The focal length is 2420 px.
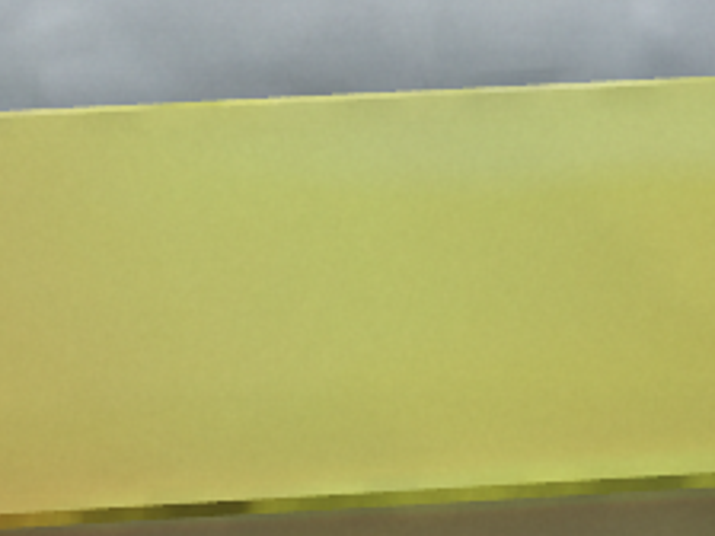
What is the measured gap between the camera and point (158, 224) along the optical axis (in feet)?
0.49

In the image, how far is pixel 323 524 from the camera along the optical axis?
0.15 m

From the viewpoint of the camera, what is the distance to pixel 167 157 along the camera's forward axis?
0.15 meters

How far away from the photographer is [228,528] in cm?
14.5

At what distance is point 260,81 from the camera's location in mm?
185

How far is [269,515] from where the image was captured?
0.470ft

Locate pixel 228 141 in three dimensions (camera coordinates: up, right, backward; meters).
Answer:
(0.008, -0.008, -0.151)

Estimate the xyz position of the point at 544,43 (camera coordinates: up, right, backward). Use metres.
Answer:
(0.017, 0.014, -0.188)

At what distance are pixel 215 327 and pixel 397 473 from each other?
1.4 cm

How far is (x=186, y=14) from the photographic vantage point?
18.7 cm

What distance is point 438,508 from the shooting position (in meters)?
0.14
